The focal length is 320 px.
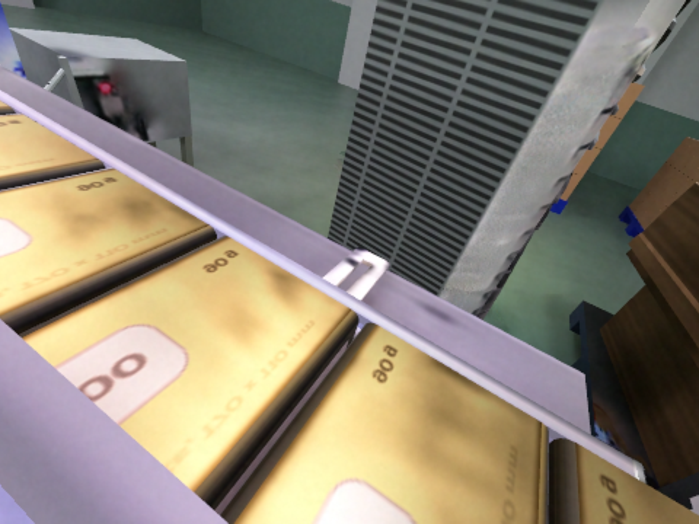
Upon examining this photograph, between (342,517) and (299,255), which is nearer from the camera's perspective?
(342,517)

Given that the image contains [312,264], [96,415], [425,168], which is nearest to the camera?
[96,415]

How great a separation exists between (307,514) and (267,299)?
0.06 m

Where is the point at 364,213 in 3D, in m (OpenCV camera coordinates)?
(0.034, -0.098, 0.636)

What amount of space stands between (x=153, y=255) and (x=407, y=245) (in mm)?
521

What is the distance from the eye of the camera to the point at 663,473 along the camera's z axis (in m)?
0.96

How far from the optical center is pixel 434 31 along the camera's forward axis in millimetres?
439

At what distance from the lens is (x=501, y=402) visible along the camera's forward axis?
0.10 meters

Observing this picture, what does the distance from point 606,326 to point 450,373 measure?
6.196 feet

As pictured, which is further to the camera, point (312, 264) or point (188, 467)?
point (312, 264)

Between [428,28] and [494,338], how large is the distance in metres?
0.44

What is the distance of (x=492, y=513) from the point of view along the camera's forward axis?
76mm

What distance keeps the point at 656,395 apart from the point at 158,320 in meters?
1.60

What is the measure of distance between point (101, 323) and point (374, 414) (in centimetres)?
8.1

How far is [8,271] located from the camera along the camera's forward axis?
0.10 meters

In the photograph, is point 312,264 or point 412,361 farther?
point 312,264

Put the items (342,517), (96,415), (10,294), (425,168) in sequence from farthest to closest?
(425,168)
(10,294)
(342,517)
(96,415)

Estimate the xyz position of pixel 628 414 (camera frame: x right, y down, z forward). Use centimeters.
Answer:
(107.2, 58.3, 115.7)

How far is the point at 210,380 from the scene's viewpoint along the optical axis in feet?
0.29

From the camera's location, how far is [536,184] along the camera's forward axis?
17.11 inches

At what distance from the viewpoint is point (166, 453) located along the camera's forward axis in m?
0.07

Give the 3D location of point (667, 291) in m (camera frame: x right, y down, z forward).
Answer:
(1.052, 0.099, 0.988)

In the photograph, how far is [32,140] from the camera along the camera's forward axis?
15.9 cm
